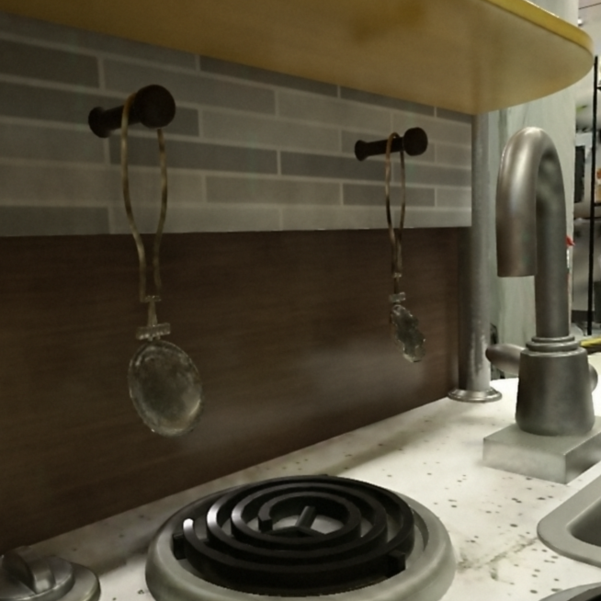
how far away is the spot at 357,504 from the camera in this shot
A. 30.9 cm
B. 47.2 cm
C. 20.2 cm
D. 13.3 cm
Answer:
A
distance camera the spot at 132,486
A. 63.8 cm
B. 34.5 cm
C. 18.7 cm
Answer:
B
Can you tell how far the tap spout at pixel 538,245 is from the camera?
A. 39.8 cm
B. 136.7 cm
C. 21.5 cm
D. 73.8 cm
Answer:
A
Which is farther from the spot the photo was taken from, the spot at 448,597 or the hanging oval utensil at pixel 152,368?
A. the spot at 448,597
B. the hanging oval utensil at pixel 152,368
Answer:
B
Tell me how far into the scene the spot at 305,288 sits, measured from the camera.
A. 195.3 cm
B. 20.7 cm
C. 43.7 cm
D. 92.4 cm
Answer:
C
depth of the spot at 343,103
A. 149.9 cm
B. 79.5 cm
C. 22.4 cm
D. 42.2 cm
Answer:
D
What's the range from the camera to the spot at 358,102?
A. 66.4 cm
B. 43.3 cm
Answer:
B
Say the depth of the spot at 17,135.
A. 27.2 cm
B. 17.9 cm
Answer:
A
